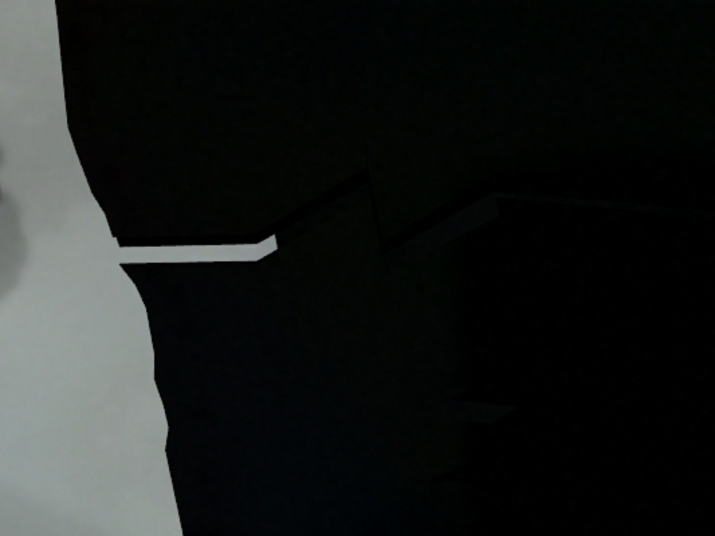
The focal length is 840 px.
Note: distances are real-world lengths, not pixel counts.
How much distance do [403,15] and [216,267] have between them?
0.033 metres

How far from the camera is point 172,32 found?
0.091 m

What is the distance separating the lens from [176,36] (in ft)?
0.297

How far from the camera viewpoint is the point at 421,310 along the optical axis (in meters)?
0.085

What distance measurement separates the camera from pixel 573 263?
3.39 inches

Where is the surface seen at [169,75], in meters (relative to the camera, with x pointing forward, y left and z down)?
(0.089, 0.020, -0.020)

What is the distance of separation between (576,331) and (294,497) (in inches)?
1.42

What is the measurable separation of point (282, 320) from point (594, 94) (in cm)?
3.9

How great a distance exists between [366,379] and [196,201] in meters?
0.025

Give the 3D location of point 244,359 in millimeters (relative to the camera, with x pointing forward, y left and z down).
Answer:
(88, 12, 10)

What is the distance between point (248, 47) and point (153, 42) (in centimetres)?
1.0

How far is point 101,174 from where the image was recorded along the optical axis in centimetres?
8.5

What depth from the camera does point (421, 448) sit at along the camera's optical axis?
0.091 m

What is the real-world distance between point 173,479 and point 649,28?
70 millimetres

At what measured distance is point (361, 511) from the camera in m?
0.095

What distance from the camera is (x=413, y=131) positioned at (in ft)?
0.277

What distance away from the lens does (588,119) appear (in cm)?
8.3

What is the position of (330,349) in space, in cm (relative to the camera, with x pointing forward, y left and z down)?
(8.7, 0.3, 0.8)
